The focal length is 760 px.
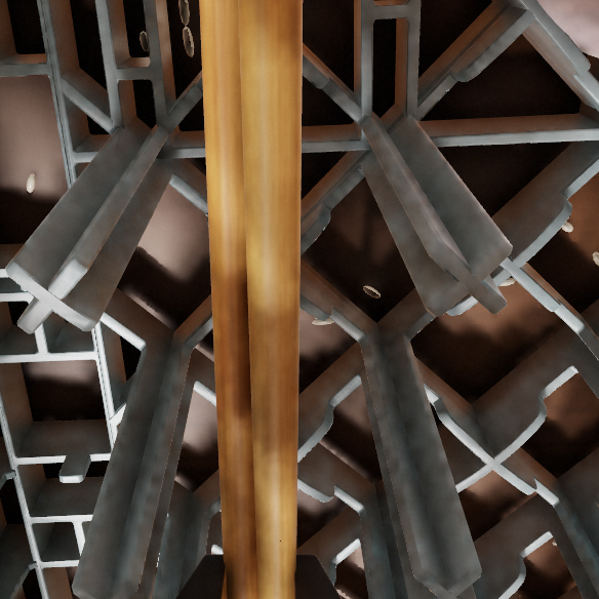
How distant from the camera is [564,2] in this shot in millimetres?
136

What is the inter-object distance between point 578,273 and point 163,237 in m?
0.107

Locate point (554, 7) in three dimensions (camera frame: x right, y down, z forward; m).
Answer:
(0.046, -0.053, 0.142)

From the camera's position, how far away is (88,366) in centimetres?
20.7

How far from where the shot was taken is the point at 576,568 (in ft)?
0.647

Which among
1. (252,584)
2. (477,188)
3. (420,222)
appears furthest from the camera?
(477,188)

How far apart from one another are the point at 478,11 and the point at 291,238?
0.100 meters

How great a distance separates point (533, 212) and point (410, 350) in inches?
1.64

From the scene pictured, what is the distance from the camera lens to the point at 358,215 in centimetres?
19.2

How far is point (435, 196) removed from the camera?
0.121m

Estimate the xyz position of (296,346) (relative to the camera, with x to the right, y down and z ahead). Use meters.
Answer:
(0.000, 0.007, 0.110)

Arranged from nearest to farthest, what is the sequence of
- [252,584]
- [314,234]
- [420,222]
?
[420,222] < [252,584] < [314,234]

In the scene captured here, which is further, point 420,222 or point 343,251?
point 343,251

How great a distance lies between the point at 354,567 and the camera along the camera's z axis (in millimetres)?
240

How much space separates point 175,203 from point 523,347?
10.0 cm

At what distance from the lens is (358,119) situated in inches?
6.45

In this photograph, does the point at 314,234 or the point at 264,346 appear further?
the point at 314,234

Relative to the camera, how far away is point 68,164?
0.166m

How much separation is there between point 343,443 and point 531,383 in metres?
0.056

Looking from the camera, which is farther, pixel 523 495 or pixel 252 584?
pixel 523 495

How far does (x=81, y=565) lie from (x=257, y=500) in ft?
0.097

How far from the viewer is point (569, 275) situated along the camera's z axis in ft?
0.656

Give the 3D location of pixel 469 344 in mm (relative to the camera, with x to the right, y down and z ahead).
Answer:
(46, 12, 208)
